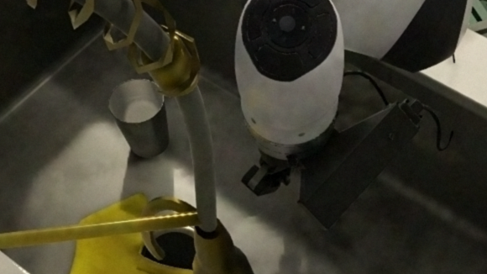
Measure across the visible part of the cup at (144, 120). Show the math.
True size ≈ 10.6 cm
Opposite edges: (125, 81), (161, 152)
Size in the image = √((161 − 125)² + (152 − 81)²) = 80 px
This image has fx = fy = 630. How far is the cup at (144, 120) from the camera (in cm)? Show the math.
Depth = focal length × true size / size in the image = 630 × 10.6 / 80 = 83.5 cm
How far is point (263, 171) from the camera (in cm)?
68.0
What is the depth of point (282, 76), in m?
0.446
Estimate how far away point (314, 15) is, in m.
0.441
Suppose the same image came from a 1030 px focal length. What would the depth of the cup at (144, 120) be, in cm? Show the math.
Depth = focal length × true size / size in the image = 1030 × 10.6 / 80 = 136.5 cm
